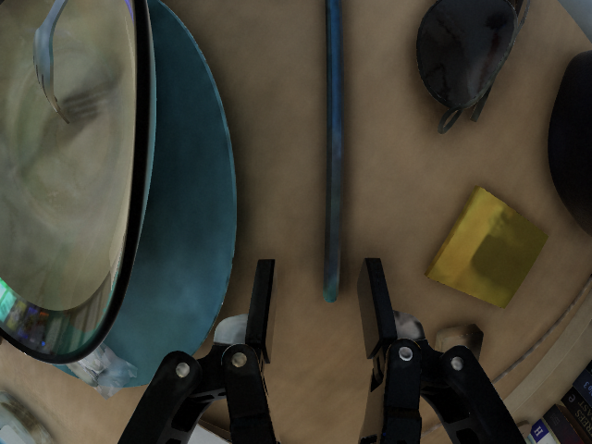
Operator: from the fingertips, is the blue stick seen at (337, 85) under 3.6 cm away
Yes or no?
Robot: no
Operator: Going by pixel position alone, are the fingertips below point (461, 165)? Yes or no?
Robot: yes
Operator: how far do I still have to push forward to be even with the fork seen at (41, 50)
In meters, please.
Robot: 0.009 m
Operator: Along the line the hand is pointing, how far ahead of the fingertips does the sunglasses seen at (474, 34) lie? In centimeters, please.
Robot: 4.4 cm
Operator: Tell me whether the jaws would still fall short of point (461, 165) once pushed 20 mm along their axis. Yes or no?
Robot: yes
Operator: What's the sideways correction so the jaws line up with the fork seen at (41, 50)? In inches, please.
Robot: left by 3.9 in
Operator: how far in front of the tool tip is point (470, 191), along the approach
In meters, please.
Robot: 0.028 m
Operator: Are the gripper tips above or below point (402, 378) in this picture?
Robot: above
